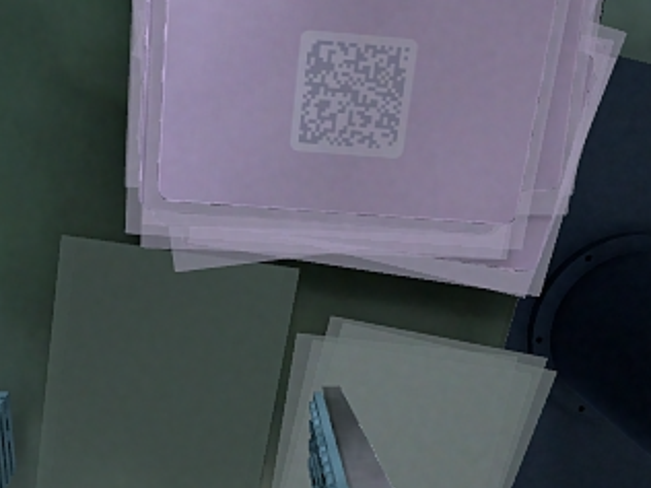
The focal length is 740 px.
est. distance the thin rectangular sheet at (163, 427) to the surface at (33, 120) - 9 centimeters
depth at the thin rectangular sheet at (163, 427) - 20 centimeters
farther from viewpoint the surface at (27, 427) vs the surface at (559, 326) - the surface at (559, 326)
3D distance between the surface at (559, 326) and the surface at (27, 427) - 60 centimeters
